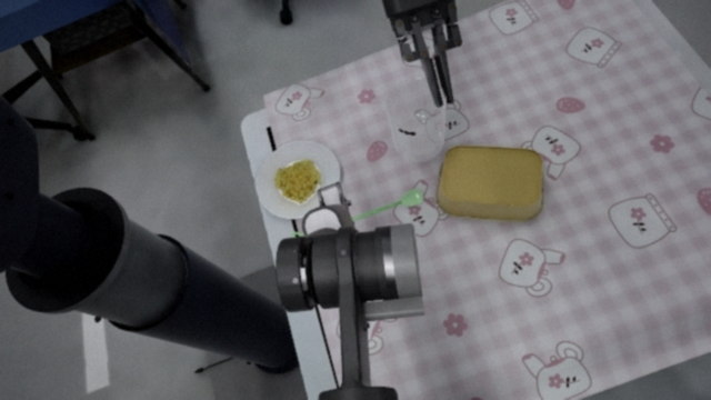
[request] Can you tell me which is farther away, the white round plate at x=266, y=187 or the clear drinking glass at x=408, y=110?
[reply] The white round plate.
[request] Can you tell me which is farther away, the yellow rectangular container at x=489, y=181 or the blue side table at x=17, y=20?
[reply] The blue side table.
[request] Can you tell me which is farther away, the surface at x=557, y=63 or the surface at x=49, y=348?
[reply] The surface at x=49, y=348.
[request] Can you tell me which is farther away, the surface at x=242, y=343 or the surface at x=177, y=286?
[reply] The surface at x=242, y=343.
